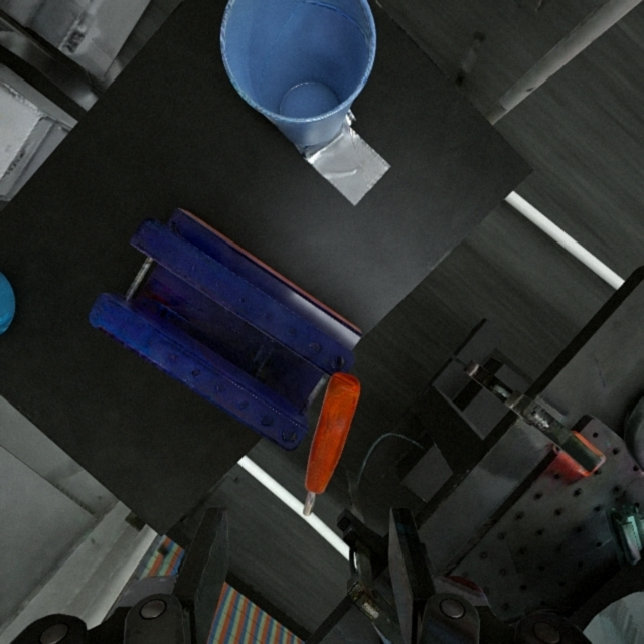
Question: how far away is the blue cup near (317,88) from the camera in this shot
Measure in millimetres. Number only.
Answer: 386

Question: how far away is point (585,592) from the camera in this shot
Measure in millimetres. Number only.
Answer: 426

Question: how far away is the blue metal rack near (210,324) from the camera in this shot
Measure in millimetres. Number only.
Answer: 419

Question: how far away is point (419,570) from the camera in this shot
Measure in millimetres. Number only.
Answer: 115

Question: how far away is point (174,539) from the camera in this shot
Measure in millimetres. Number only.
Answer: 1456

Question: how far away is point (28,507) from the camera in this shot
Measure in millimetres. Number only.
Answer: 1341

Question: So how far away from us is point (529,51) in this picture (millimetres)? Number only.
Answer: 1284

